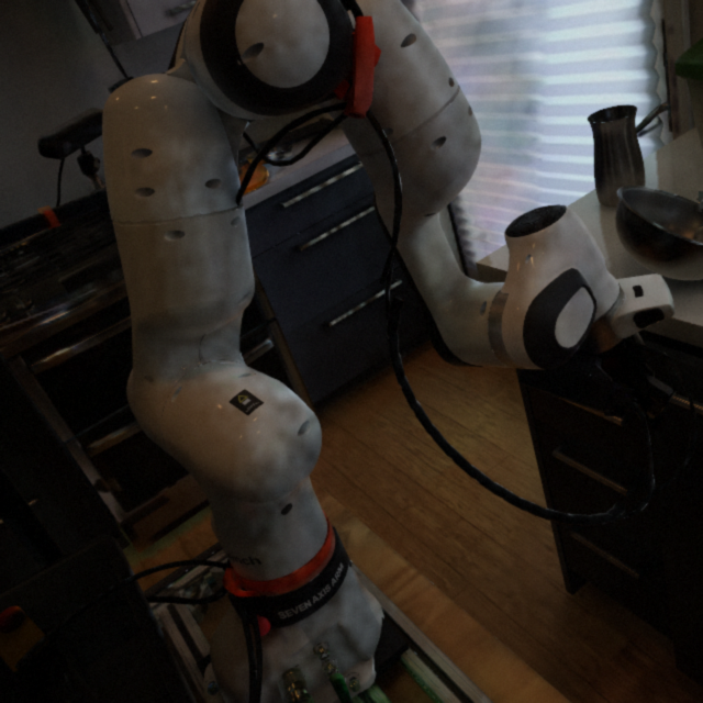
(1) Is the tall steel pitcher at (612, 142) or the point at (500, 631) the nearer one?
Solution: The tall steel pitcher at (612, 142) is nearer the lens.
(2) Which lies at a shorter distance from the camera: the point at (468, 391) or the steel mixing bowl at (660, 238)?
Solution: The closer one is the steel mixing bowl at (660, 238).
(3) Is the point at (193, 538) further back in the scene than the point at (559, 294)? Return a boolean.
Solution: true
(4) how far away is the point at (309, 660) from the camera in this shot
Solution: I'd estimate 72.3 cm.
(5) How far away does the point at (148, 115) sit from the point where this was shot?
Solution: 51.3 cm from the camera.
